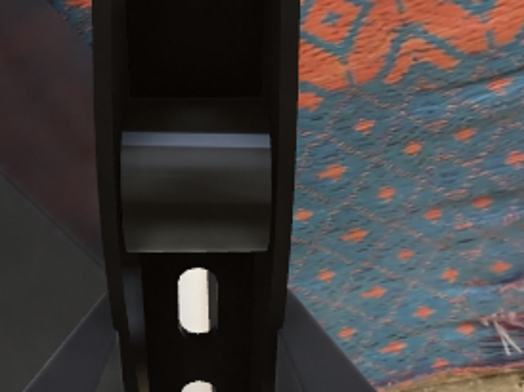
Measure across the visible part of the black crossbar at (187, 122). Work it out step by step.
Real span ≈ 2.0 cm
Edge pixels: (93, 122), (295, 122)
Span in pixels = 295 − 93 = 202 px
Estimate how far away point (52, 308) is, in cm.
31.4
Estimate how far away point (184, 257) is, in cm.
10.4
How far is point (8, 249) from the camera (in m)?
0.30
